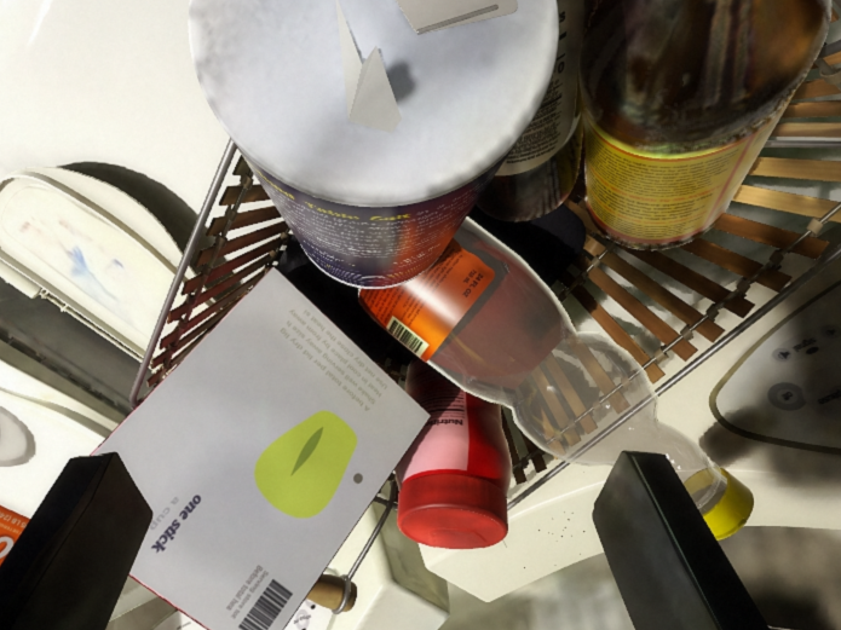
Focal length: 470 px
Q1. Could you tell me how far to the left or right the bottle at (718, 67) is from the fingers? Roughly is fine. Write numbers in words.
A1. ten centimetres right

Q2. How far to go forward till I'm level with the brown wicker basket at (762, 276)? Roughly is fine. Write numbers in words.
A2. fourteen centimetres

Q3. Before grasping the brown wicker basket at (762, 276), should you move the gripper right? Reply YES or NO.
A3. YES

Q4. Give the lateral move that would center the gripper on the detergent compartment lid at (93, 263). Roughly is fine. Write numbers in words.
A4. nineteen centimetres left

Q5. In this wrist-cam shot, is pixel (11, 357) right of the fingers? Reply YES or NO.
A5. NO

